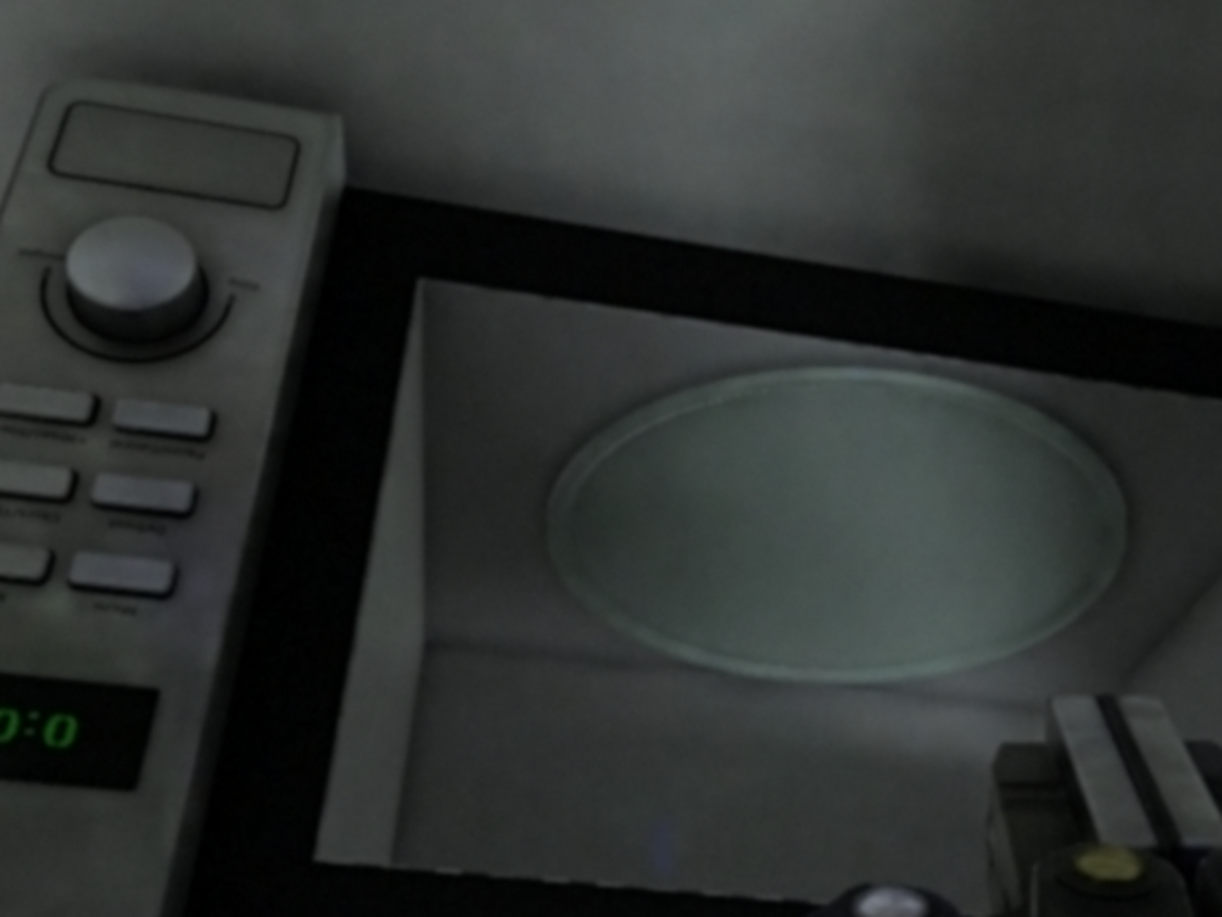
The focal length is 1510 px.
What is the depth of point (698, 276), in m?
0.458
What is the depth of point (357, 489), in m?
0.398
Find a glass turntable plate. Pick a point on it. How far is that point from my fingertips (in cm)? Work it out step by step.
Where the fingertips would meet: at (1098, 780), depth ≈ 16.7 cm
Glass turntable plate: at (779, 512), depth ≈ 53.4 cm
Forward = object depth − fingertip depth = 53.4 − 16.7 = 36.7 cm
Right of the fingertips ≈ -4.1 cm
Down from the fingertips ≈ -5.8 cm
Distance = √(forward² + right² + down²) = √(36.7² + (-4.1)² + (-5.8)²) = 37.4 cm
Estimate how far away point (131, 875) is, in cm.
31.7
